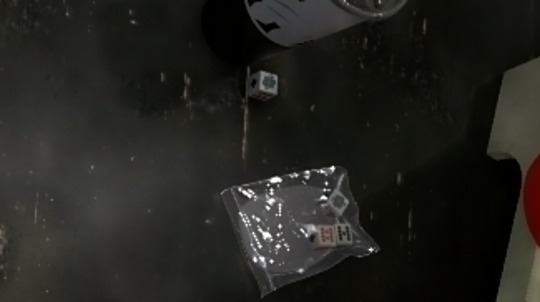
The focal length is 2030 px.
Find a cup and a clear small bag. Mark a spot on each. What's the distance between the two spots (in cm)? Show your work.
Cup: pixel (288, 12), depth ≈ 139.7 cm
Clear small bag: pixel (309, 226), depth ≈ 145.9 cm
Difference across the image ≈ 15.3 cm
Depth difference = 145.9 − 139.7 = 6.2 cm
Straight-line distance = √(difference across the image² + depth difference²) = √(15.3² + 6.2²) = 16.5 cm
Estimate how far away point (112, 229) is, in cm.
138.5
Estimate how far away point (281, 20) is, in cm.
140.7
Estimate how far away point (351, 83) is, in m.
1.549
